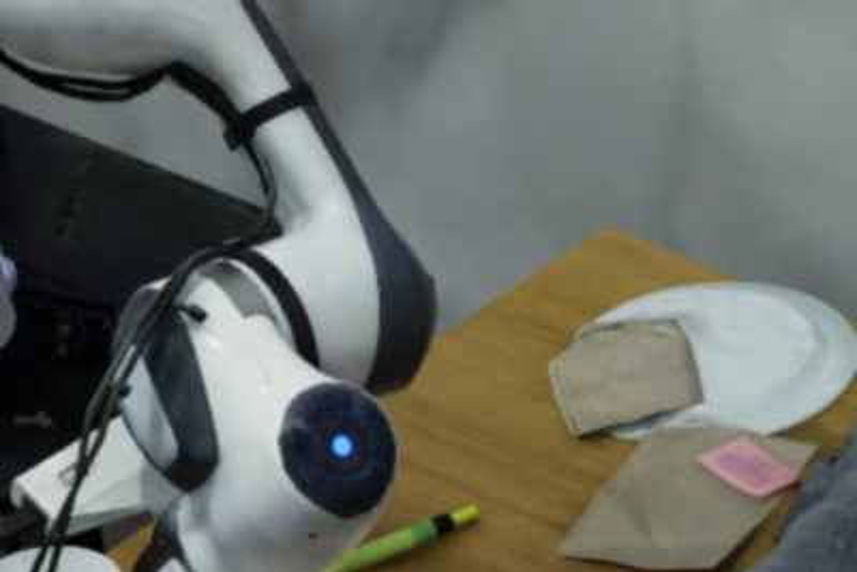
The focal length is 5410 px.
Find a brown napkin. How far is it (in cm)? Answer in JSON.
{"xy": [585, 378], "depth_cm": 342.2}
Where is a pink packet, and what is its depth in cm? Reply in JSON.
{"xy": [765, 470], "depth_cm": 331.4}
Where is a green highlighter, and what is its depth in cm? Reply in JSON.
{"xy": [399, 538], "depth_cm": 329.8}
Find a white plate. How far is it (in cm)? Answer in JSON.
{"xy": [778, 375], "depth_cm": 338.6}
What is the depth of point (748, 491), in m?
3.297
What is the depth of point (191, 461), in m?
2.857
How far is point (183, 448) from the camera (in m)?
2.854
